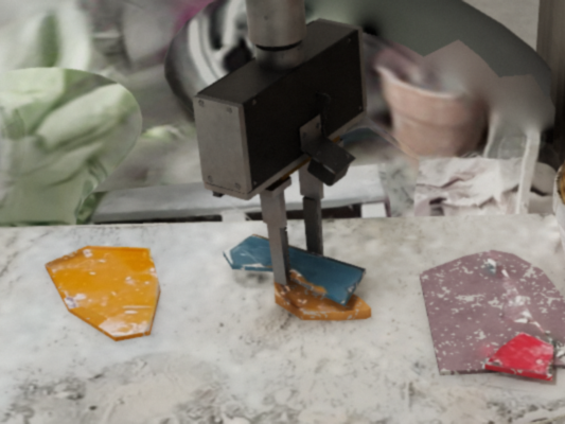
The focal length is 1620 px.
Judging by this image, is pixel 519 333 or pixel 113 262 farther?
pixel 113 262

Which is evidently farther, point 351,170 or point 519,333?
point 351,170

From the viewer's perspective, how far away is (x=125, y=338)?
4.153 feet

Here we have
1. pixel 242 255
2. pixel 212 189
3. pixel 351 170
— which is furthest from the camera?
pixel 351 170

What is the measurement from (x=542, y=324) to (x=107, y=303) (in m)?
0.346

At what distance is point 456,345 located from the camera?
4.044ft

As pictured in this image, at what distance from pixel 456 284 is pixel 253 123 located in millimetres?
239

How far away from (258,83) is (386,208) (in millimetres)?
1446

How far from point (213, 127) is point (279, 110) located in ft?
0.174

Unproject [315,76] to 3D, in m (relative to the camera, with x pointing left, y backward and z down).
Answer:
(-0.025, -1.227, -0.103)

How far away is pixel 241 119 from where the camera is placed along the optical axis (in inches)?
45.75

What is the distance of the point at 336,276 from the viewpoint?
1290mm

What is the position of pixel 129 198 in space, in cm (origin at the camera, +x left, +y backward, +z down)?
(25.2, -267.6, -2.2)

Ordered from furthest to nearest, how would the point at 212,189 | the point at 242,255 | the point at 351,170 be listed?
1. the point at 351,170
2. the point at 242,255
3. the point at 212,189

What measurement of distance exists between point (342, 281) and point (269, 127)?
0.158 meters

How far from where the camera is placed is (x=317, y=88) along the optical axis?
1.233 m

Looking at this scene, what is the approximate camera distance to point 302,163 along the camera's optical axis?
1.248m

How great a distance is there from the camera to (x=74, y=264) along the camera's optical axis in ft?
4.447

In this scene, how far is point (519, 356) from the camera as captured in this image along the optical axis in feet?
3.962

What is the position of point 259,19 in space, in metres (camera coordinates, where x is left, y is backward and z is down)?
(0.017, -1.186, -0.141)

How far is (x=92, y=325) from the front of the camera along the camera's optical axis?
50.50 inches

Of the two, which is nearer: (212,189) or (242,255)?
(212,189)

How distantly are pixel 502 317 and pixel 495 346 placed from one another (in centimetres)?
3.9
